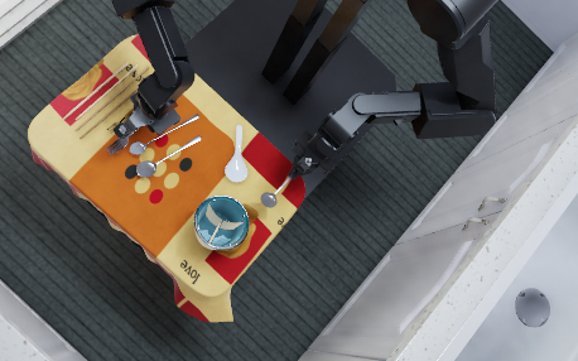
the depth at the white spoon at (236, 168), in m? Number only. 1.40
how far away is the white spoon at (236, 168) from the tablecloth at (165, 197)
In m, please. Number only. 0.19
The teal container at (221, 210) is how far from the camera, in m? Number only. 1.33
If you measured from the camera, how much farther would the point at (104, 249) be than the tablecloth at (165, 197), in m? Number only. 0.44
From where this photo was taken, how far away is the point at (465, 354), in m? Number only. 1.35
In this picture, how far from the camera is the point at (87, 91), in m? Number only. 1.35
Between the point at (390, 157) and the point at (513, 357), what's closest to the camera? point at (513, 357)
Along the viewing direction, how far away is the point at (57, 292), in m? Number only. 1.70
